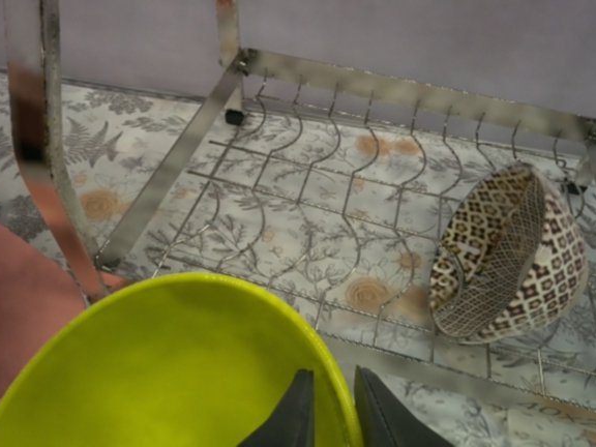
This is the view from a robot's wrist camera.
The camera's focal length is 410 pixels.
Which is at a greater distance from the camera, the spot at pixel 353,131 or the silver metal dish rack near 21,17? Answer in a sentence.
The spot at pixel 353,131, it's more distant.
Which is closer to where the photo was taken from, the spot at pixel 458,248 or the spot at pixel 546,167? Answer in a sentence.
It looks like the spot at pixel 458,248 is nearer.
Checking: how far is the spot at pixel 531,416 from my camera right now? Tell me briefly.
Looks like 27 centimetres.
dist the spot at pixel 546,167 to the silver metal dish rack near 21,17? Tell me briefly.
Somewhere around 49 centimetres.
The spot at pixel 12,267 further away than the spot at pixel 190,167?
No
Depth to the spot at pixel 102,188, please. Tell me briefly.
Depth: 40 centimetres.
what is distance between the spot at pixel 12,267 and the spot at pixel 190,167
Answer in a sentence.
It comes to 18 centimetres.
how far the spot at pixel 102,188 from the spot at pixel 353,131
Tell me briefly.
~27 centimetres
